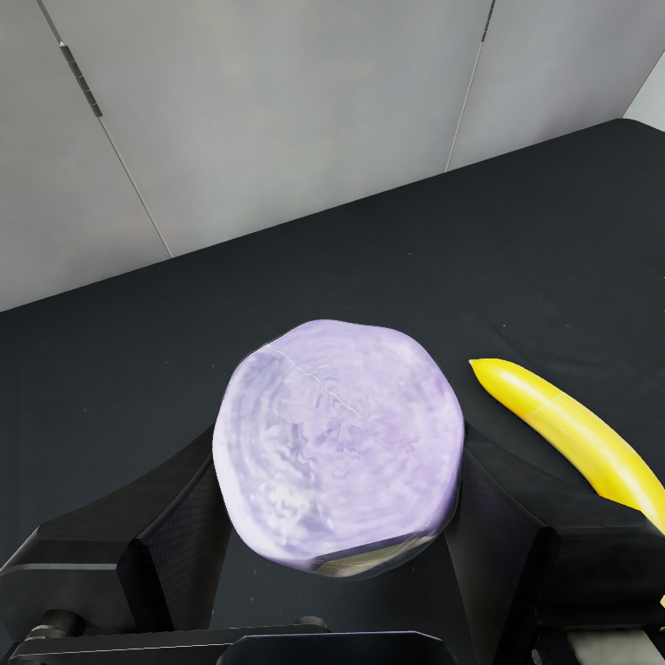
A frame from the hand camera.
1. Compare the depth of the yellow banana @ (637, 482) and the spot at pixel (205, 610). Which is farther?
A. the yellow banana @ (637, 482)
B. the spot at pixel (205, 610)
A. the yellow banana @ (637, 482)
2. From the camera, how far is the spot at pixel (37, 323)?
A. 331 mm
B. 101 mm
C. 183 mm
A. 331 mm
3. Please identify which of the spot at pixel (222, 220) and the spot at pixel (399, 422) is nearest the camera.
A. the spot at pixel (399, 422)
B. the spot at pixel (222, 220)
A. the spot at pixel (399, 422)
